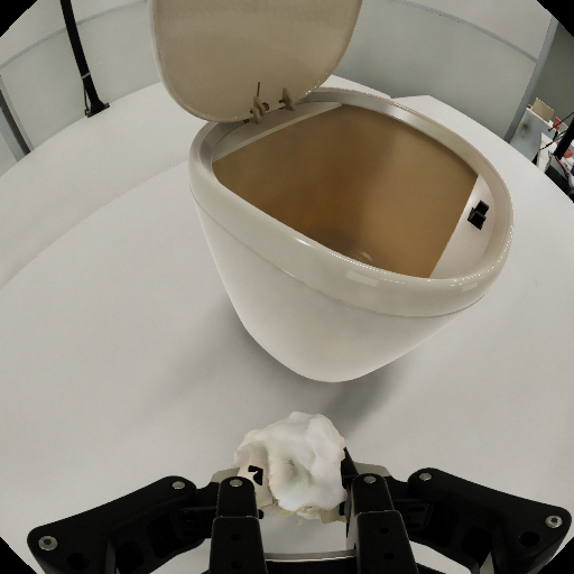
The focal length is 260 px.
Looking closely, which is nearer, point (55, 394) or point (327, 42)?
point (327, 42)

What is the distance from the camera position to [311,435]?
83 mm

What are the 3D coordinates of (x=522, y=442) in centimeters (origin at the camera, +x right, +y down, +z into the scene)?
(21.6, 14.2, 13.9)

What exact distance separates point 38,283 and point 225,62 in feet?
1.021

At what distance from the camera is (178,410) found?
16.1 centimetres

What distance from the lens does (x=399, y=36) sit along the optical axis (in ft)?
1.832

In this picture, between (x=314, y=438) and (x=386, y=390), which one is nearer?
(x=314, y=438)

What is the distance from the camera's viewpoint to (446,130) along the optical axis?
106mm

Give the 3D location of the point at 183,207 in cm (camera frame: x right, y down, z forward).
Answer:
(-11.2, -8.6, 26.0)

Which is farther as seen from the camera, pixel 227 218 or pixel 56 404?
pixel 56 404

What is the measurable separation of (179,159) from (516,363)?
467 millimetres

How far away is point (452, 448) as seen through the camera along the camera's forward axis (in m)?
0.146

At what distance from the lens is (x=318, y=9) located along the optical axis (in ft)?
0.234

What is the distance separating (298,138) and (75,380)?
0.849 feet

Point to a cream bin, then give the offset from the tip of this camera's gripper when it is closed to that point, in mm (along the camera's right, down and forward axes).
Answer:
[278, 188], offset (-11, -153, 66)

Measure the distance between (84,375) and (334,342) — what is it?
211 mm

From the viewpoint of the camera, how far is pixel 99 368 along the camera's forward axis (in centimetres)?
17.1

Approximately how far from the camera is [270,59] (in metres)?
0.085
